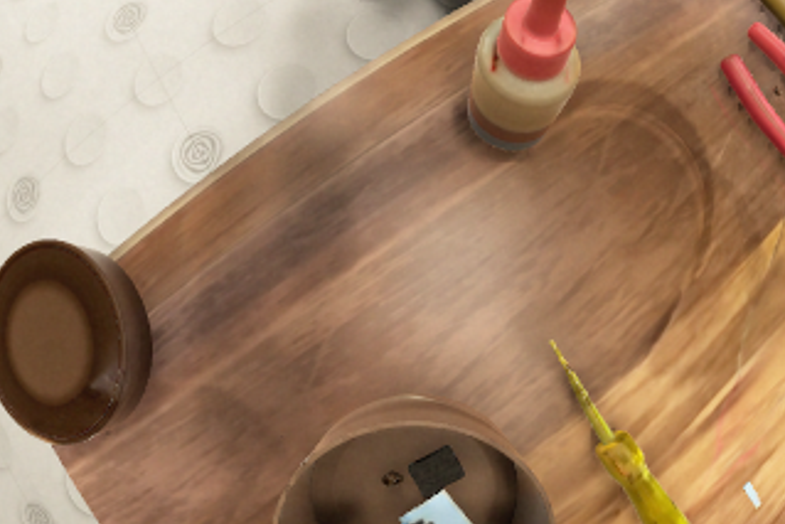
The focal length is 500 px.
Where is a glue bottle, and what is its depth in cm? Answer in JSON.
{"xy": [503, 97], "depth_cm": 16.9}
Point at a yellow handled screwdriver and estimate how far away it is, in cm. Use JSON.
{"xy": [658, 510], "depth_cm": 18.5}
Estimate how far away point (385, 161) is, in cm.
22.5
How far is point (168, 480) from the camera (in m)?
0.21
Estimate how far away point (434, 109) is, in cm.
22.8
